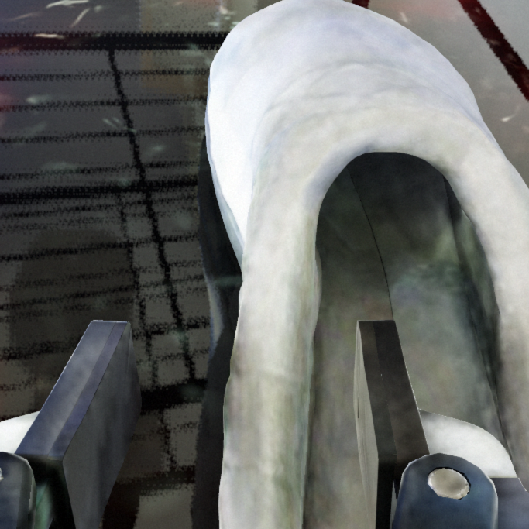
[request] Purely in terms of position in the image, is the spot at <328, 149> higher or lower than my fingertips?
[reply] higher
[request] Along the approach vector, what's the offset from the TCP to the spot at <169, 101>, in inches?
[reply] approx. 5.4 in
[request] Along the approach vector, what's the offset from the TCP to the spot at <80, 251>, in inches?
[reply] approx. 2.7 in
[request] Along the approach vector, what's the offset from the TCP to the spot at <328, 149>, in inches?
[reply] approx. 0.5 in
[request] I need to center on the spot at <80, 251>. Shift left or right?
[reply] left
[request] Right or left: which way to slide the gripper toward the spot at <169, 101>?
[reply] left
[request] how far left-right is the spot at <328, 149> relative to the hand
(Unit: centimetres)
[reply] right by 1.6 cm
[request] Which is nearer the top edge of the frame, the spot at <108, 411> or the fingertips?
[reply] the fingertips
